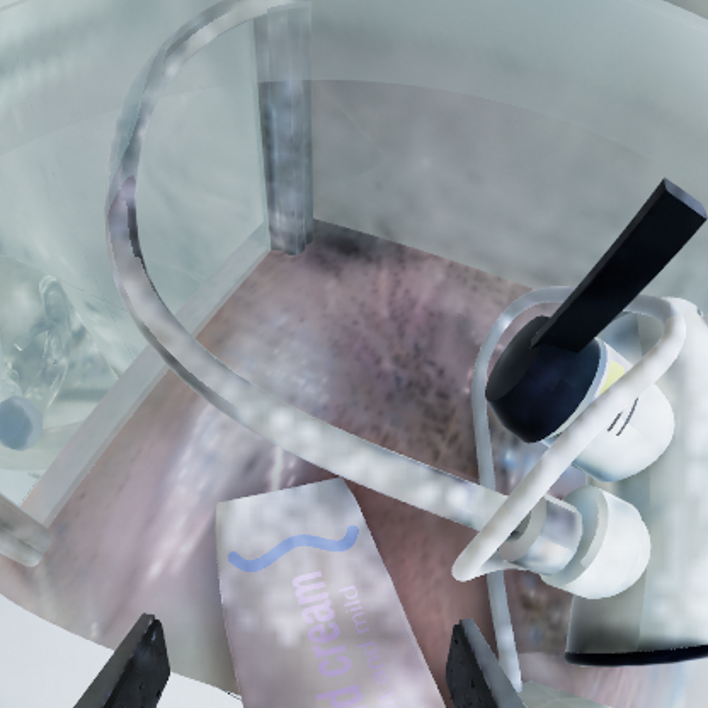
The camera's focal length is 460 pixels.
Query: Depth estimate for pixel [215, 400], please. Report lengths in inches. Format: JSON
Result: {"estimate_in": 5.4}
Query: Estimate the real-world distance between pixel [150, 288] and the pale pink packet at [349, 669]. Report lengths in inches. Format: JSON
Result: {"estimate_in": 5.7}
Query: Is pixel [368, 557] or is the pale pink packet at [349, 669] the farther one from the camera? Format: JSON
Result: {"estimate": "pixel [368, 557]"}
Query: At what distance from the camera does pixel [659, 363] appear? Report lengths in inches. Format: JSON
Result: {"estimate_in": 3.9}
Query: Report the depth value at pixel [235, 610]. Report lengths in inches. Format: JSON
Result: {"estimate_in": 5.4}
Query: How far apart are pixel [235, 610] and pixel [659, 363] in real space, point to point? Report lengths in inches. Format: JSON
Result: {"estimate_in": 5.8}
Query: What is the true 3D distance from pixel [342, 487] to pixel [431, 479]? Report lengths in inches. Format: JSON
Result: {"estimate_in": 2.0}
